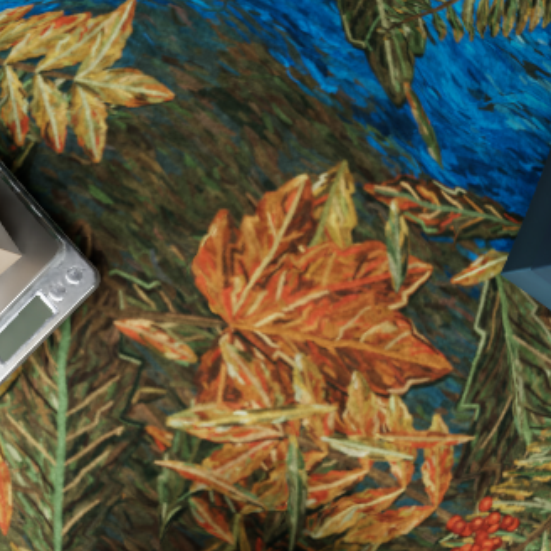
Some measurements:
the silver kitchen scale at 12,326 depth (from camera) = 259 mm
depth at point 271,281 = 287 mm
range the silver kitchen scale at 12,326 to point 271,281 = 145 mm
